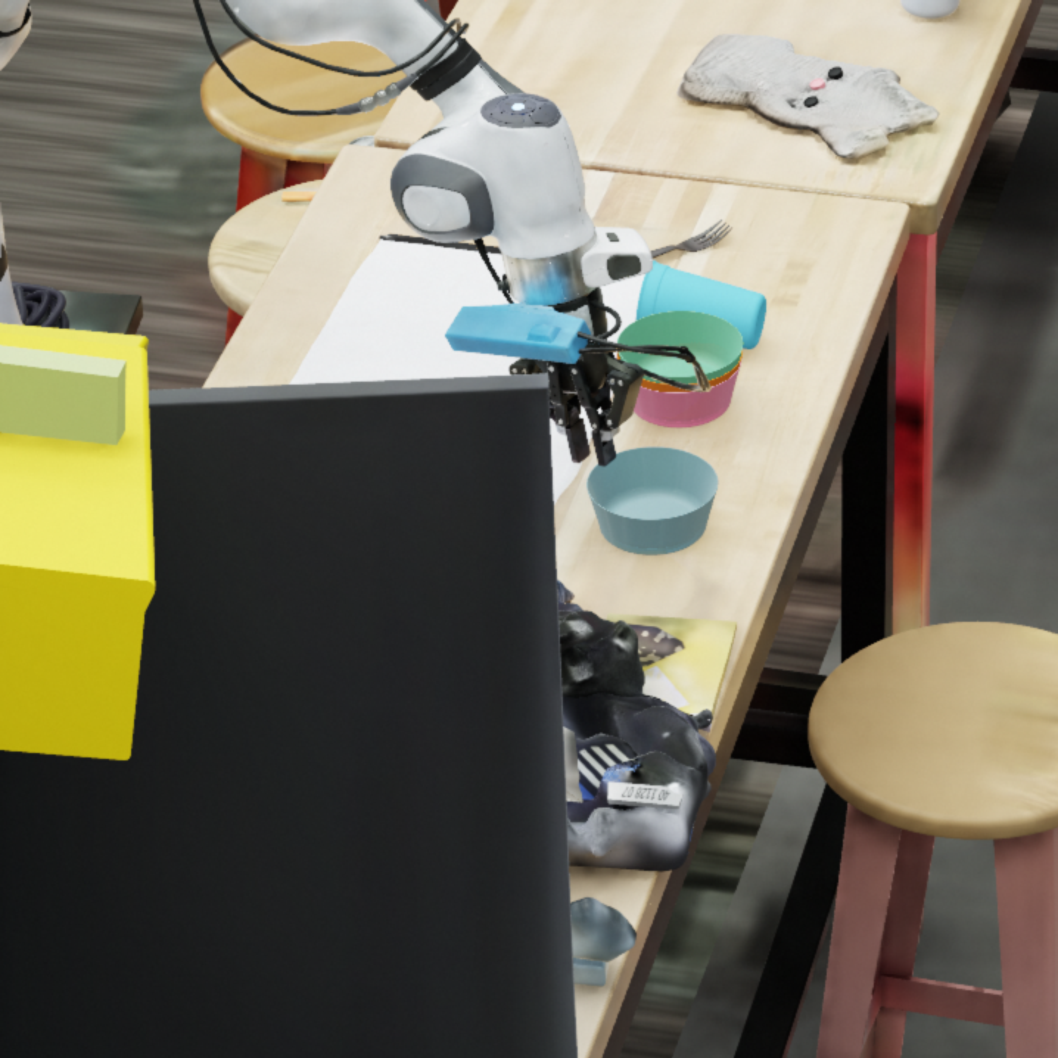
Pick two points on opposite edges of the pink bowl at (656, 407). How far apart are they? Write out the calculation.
Actual size ≈ 9.4 cm
Edge pixels: (636, 414), (733, 391)
Size in the image = √((733 − 636)² + (414 − 391)²) = 100 px
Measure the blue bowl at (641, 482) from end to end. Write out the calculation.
Actual size ≈ 11.0 cm
Edge pixels: (591, 501), (712, 501)
Size in the image = 712 − 591 = 121 px
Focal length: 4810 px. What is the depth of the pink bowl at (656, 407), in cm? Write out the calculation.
Distance from the camera = focal length × actual size / size in the image = 4810 × 9.4 / 100 = 452.1 cm
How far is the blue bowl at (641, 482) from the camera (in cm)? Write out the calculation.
Distance from the camera = focal length × actual size / size in the image = 4810 × 11.0 / 121 = 437.3 cm
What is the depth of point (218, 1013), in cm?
325.7
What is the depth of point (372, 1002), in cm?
326.4
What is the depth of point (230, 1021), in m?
3.262
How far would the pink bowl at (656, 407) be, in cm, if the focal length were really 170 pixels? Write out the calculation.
Distance from the camera = focal length × actual size / size in the image = 170 × 9.4 / 100 = 16.0 cm
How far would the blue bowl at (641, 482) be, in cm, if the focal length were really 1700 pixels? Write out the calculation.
Distance from the camera = focal length × actual size / size in the image = 1700 × 11.0 / 121 = 154.5 cm
